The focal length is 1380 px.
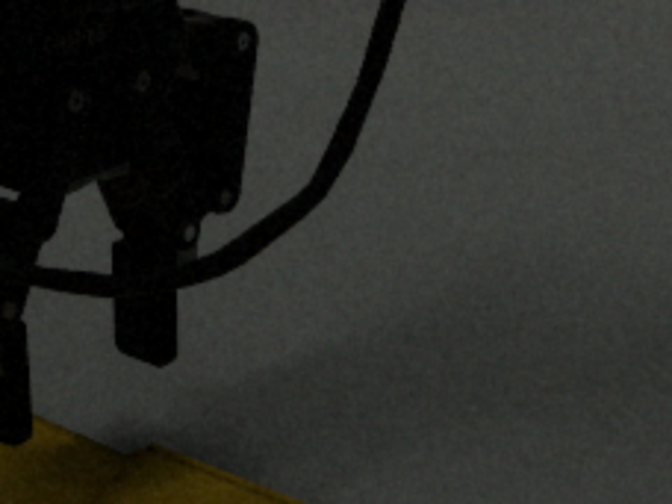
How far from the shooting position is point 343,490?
402mm

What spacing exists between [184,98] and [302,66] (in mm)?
479

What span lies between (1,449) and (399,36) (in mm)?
655

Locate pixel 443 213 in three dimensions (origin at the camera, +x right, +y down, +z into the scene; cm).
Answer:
(5.0, -1.8, 64.2)

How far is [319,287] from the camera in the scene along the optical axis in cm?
54.9

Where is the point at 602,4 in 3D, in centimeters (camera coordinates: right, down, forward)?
(22.4, -20.7, 117.3)

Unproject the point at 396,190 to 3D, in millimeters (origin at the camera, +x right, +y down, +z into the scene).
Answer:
(29, -30, 672)

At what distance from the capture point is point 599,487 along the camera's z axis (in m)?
0.41

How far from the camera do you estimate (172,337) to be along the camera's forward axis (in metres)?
0.43

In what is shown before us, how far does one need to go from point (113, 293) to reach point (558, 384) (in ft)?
0.81

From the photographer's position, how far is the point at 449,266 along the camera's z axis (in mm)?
578

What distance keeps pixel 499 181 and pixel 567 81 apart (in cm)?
23.5

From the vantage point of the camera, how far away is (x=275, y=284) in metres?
0.55

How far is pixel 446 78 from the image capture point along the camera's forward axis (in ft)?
2.94

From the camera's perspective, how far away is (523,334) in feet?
1.69

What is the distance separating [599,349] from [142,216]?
0.18 metres

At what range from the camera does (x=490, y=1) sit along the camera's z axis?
115.8 centimetres
